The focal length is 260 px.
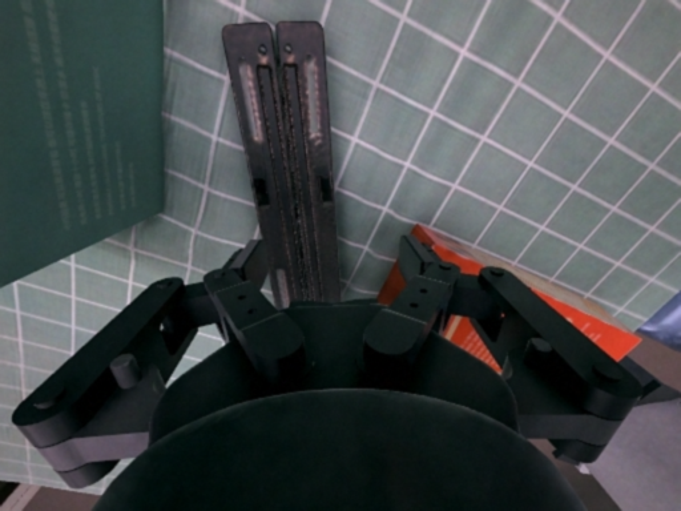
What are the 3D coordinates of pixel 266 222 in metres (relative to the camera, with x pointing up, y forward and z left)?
(0.025, 0.205, 0.058)

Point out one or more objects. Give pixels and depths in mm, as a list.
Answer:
- black folded laptop stand (275, 209): 201 mm

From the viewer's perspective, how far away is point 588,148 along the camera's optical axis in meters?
0.20

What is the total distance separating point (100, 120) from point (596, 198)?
1.162 feet

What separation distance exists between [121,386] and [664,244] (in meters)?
0.40

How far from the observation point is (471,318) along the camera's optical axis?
0.11 meters

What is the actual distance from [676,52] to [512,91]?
111 mm

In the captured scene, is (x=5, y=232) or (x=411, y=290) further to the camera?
(x=5, y=232)

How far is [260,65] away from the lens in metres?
0.16

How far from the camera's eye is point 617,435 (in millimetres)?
333

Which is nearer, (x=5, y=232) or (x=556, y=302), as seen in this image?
(x=5, y=232)

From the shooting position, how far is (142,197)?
0.18 m

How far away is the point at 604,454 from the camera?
1.120 feet

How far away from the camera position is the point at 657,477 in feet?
0.97

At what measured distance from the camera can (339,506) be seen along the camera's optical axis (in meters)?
0.02

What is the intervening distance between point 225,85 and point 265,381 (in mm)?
194

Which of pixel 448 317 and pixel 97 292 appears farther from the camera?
pixel 97 292

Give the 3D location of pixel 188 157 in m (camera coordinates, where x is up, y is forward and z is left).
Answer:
(0.072, 0.194, 0.113)
